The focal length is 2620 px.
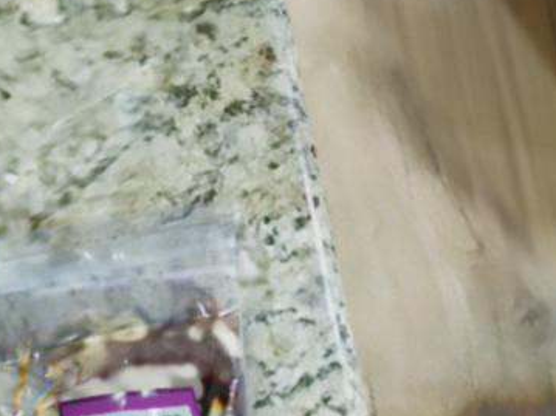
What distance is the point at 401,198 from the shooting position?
6.989 ft

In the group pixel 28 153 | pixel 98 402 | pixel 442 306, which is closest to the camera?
pixel 98 402

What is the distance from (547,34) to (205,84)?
0.991 meters

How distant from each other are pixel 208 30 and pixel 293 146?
0.228ft

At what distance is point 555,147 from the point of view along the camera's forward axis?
7.060 ft

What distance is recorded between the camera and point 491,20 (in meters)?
2.180

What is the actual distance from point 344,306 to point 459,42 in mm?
992

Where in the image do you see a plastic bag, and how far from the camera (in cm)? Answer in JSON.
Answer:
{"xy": [20, 364], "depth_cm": 114.0}

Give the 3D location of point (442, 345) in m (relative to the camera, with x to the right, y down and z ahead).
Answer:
(0.131, 0.110, 2.097)

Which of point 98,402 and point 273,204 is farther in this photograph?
point 273,204

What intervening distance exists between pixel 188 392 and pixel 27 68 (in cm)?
18.5

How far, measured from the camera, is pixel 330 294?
1202mm

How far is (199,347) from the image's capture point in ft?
3.792

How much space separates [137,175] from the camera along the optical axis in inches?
47.71

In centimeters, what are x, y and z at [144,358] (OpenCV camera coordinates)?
(-5.8, 6.5, 114.2)

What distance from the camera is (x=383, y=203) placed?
6.981 ft

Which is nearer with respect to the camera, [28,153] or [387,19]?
[28,153]

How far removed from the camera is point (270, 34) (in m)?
1.236
